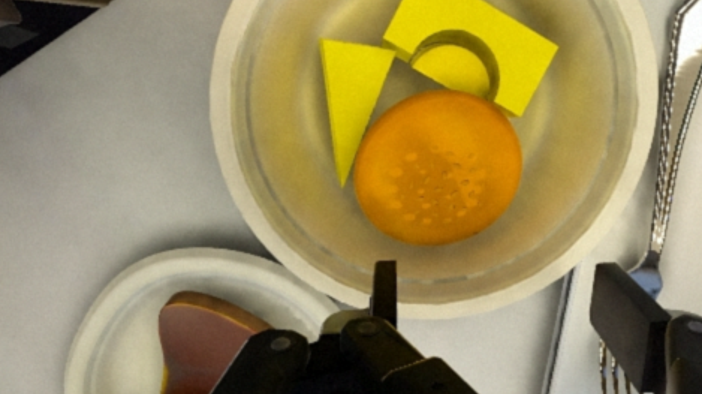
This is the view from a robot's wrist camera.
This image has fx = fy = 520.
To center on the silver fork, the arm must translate right.
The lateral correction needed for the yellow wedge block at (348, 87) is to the left.
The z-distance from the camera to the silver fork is 21 centimeters.
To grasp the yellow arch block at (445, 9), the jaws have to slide left.
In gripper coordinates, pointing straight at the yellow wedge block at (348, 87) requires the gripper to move up.
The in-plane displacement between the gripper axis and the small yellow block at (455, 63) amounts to 1 centimeter to the left and 7 centimeters up.
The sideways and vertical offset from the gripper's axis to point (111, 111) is 16 centimeters to the left and 4 centimeters up.
